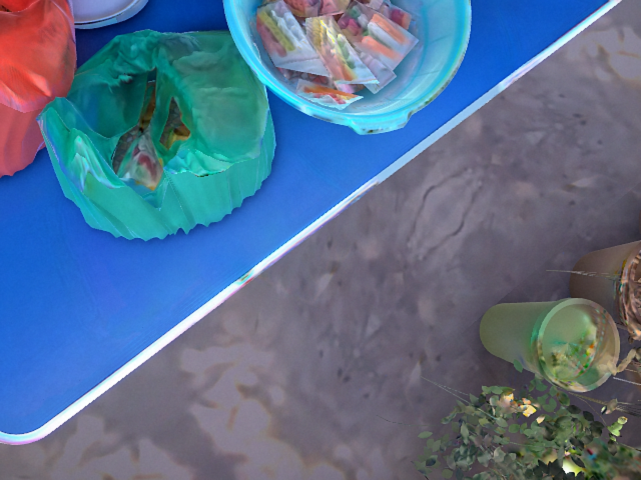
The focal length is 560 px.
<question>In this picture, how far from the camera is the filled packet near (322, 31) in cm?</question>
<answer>69.8</answer>
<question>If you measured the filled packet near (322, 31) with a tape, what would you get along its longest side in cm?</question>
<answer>10.1</answer>
